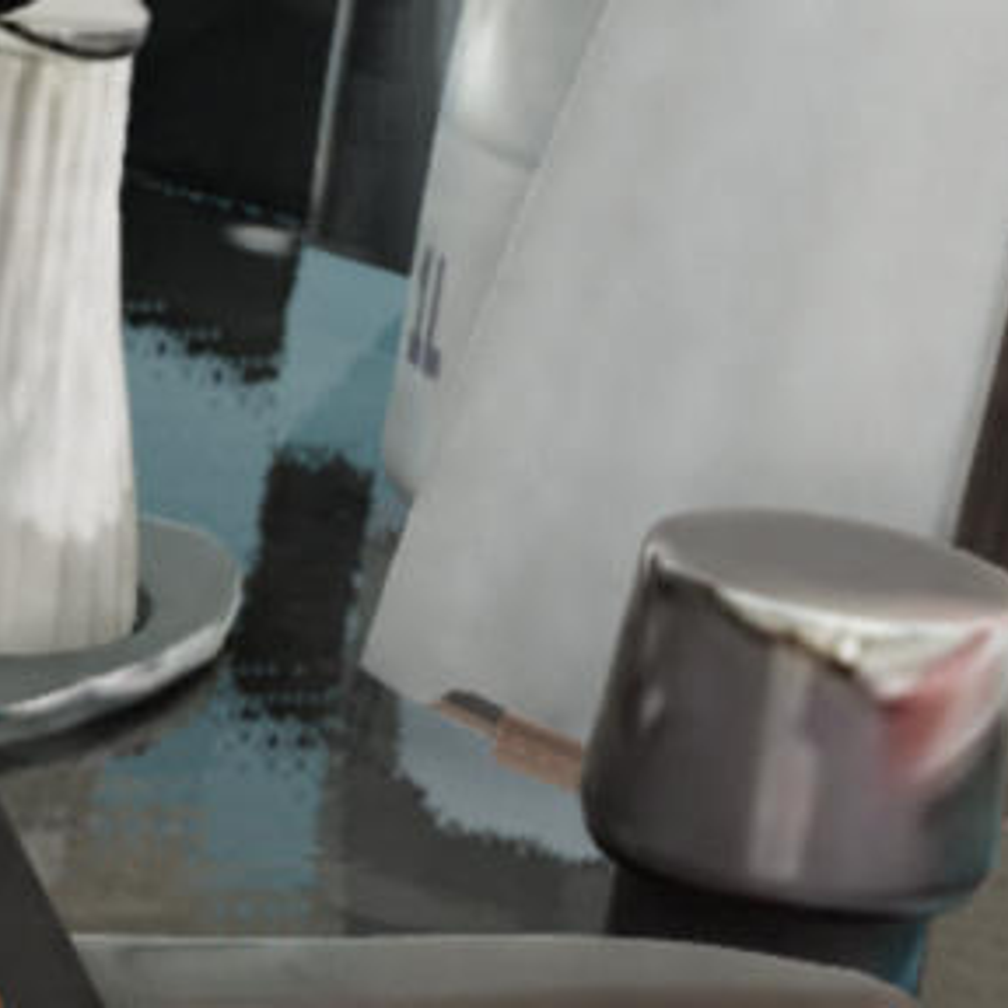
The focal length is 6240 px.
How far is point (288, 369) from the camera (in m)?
1.103
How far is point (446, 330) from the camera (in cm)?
100.7
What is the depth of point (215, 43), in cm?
122.5
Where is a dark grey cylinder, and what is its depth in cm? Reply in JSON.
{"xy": [806, 750], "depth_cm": 78.5}
